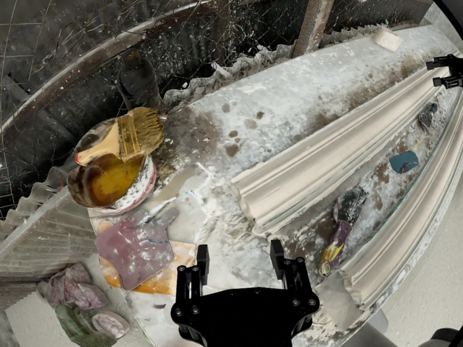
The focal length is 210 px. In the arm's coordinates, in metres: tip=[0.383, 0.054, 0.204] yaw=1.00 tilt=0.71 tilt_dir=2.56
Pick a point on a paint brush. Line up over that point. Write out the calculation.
Paint brush: at (123, 135)
Where the gripper would land: (235, 250)
Error right in the image ≈ -0.164 m
Error up in the image ≈ 0.172 m
Image right, in the arm's axes = (cos(yaw), sin(yaw)) = (cos(1.00), sin(1.00)) = (0.540, 0.841)
Image up, in the arm's axes = (-sin(yaw), cos(yaw)) = (-0.841, 0.540)
Move = error right × image right + error up × image up = -0.164 × (0.540, 0.841) + 0.172 × (-0.841, 0.540) = (-0.233, -0.045) m
Goal = tip + move = (0.383, 0.054) + (-0.233, -0.045) = (0.150, 0.009) m
Distance to move = √((-0.233)² + (-0.045)²) = 0.237 m
Lined up before the move (within 0.02 m)? 0.237 ≥ 0.02, so no
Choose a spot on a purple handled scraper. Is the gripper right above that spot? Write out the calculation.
Purple handled scraper: at (344, 205)
Where the gripper would land: (235, 250)
Error right in the image ≈ 0.195 m
Error up in the image ≈ 0.056 m
Image right, in the arm's axes = (cos(yaw), sin(yaw)) = (cos(1.00), sin(1.00)) = (0.540, 0.841)
Image up, in the arm's axes = (-sin(yaw), cos(yaw)) = (-0.841, 0.540)
Move = error right × image right + error up × image up = 0.195 × (0.540, 0.841) + 0.056 × (-0.841, 0.540) = (0.058, 0.194) m
Goal = tip + move = (0.383, 0.054) + (0.058, 0.194) = (0.441, 0.248) m
Distance to move = √(0.058² + 0.194²) = 0.202 m
Lined up (within 0.02 m)? 0.202 ≥ 0.02, so no
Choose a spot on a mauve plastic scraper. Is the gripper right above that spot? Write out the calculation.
Mauve plastic scraper: at (146, 241)
Where the gripper would land: (235, 250)
Error right in the image ≈ -0.145 m
Error up in the image ≈ 0.016 m
Image right, in the arm's axes = (cos(yaw), sin(yaw)) = (cos(1.00), sin(1.00)) = (0.540, 0.841)
Image up, in the arm's axes = (-sin(yaw), cos(yaw)) = (-0.841, 0.540)
Move = error right × image right + error up × image up = -0.145 × (0.540, 0.841) + 0.016 × (-0.841, 0.540) = (-0.092, -0.113) m
Goal = tip + move = (0.383, 0.054) + (-0.092, -0.113) = (0.291, -0.059) m
Distance to move = √((-0.092)² + (-0.113)²) = 0.146 m
Lined up (within 0.02 m)? 0.146 ≥ 0.02, so no
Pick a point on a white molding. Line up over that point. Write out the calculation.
White molding: at (369, 133)
Where the gripper would land: (235, 250)
Error right in the image ≈ 0.288 m
Error up in the image ≈ 0.192 m
Image right, in the arm's axes = (cos(yaw), sin(yaw)) = (cos(1.00), sin(1.00)) = (0.540, 0.841)
Image up, in the arm's axes = (-sin(yaw), cos(yaw)) = (-0.841, 0.540)
Move = error right × image right + error up × image up = 0.288 × (0.540, 0.841) + 0.192 × (-0.841, 0.540) = (-0.006, 0.346) m
Goal = tip + move = (0.383, 0.054) + (-0.006, 0.346) = (0.377, 0.400) m
Distance to move = √((-0.006)² + 0.346²) = 0.346 m
Lined up before the move (within 0.02 m)? 0.346 ≥ 0.02, so no
